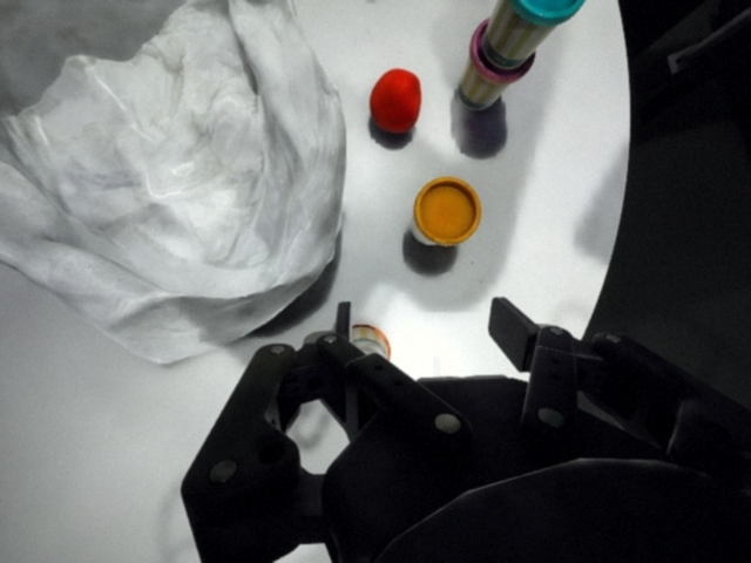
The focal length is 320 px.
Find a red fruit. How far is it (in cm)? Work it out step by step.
Position in the image: (388, 90)
Edges: (369, 100), (421, 100)
Size in the image = 421 − 369 = 52 px
Physical size ≈ 4.2 cm
Depth = focal length × physical size ÷ size in the image = 320 × 4.2 ÷ 52 = 25.8 cm
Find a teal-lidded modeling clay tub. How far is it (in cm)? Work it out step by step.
Position in the image: (499, 41)
Edges: (487, 26), (534, 49)
Size in the image = √((534 − 487)² + (49 − 26)²) = 52 px
Physical size ≈ 3.7 cm
Depth = focal length × physical size ÷ size in the image = 320 × 3.7 ÷ 52 = 22.8 cm
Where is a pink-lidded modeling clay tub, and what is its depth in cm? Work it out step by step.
Position in the image: (469, 83)
Edges: (461, 76), (495, 99)
Size in the image = √((495 − 461)² + (99 − 76)²) = 41 px
Physical size ≈ 3.5 cm
Depth = focal length × physical size ÷ size in the image = 320 × 3.5 ÷ 41 = 27.3 cm
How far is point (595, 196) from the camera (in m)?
0.306
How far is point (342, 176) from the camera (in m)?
0.218
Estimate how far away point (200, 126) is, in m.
0.270
